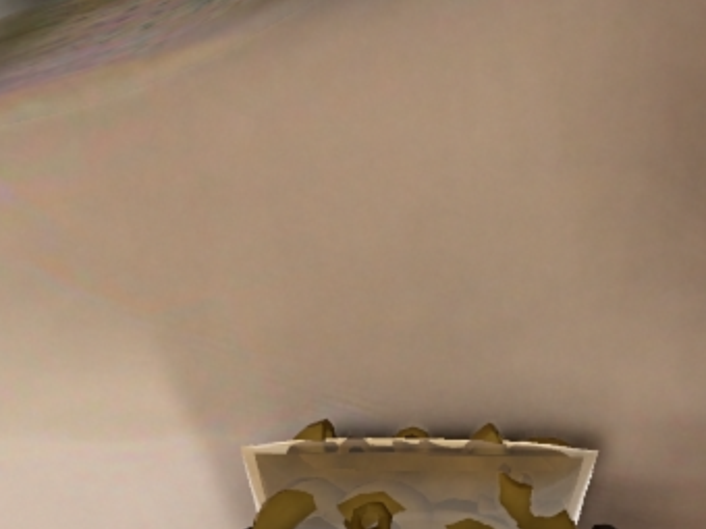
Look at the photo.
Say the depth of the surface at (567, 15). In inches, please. Looks like 2.5 in.
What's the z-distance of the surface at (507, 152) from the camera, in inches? The camera is 2.9 in from the surface at (507, 152).
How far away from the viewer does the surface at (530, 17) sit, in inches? The depth is 2.6 in.
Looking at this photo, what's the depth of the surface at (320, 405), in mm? Somewhere near 101 mm.
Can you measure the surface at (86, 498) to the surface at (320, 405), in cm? Straight line: 5.0 cm.
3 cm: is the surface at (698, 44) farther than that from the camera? Yes
